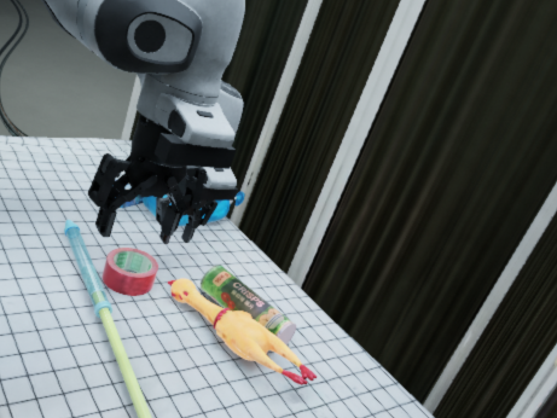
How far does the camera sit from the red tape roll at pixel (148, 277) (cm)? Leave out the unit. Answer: 110.8
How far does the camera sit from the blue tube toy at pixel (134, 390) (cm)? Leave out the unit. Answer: 87.8
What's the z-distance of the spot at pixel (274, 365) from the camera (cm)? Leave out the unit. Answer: 99.9
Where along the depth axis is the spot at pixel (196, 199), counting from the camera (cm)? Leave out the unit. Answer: 77.1
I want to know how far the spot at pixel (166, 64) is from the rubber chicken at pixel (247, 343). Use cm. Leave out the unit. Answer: 57.7
